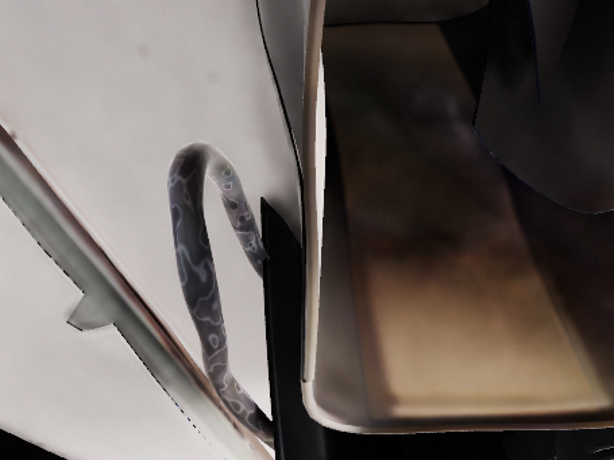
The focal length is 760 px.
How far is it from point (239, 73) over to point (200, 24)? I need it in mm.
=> The Euclidean distance from point (239, 73) to point (200, 24) measures 33 millimeters.
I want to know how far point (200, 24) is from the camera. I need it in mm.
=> The camera is separated from point (200, 24) by 373 millimeters.
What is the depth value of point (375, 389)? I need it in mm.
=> The depth of point (375, 389) is 224 millimeters.
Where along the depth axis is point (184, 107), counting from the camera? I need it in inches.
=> Point (184, 107) is at a depth of 16 inches.
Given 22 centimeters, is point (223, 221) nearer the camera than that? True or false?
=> false
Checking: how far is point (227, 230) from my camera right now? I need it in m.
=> The camera is separated from point (227, 230) by 0.47 meters.
